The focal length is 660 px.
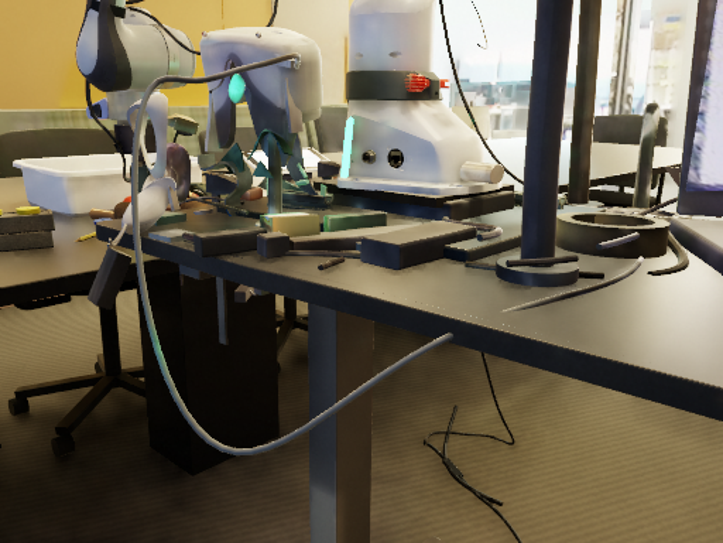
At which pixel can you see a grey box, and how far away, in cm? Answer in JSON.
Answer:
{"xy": [6, 245], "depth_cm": 106.8}

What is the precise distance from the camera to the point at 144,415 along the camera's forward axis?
2.08m

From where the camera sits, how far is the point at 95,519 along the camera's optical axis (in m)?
1.57

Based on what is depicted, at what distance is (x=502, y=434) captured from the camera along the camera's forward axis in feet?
6.49

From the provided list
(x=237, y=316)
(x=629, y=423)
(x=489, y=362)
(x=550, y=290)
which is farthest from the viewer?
(x=489, y=362)

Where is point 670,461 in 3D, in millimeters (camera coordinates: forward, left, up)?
(1840, -860, -530)

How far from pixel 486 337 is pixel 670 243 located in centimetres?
33.3

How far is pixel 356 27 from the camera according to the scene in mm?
816

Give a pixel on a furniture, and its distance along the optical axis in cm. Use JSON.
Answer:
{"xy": [110, 355], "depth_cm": 205.7}

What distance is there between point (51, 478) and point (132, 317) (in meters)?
1.31

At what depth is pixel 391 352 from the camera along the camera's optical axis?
2.60 m

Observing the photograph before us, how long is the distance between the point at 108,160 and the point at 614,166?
1.78 metres

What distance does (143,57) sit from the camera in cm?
98.3

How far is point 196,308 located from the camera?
1662mm

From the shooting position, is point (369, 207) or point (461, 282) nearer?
point (461, 282)

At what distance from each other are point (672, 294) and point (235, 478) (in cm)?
144.2

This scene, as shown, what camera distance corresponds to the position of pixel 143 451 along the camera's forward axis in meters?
1.87

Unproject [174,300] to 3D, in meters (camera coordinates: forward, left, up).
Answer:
(1.644, 0.466, -0.072)

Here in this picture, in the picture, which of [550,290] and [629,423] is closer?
[550,290]
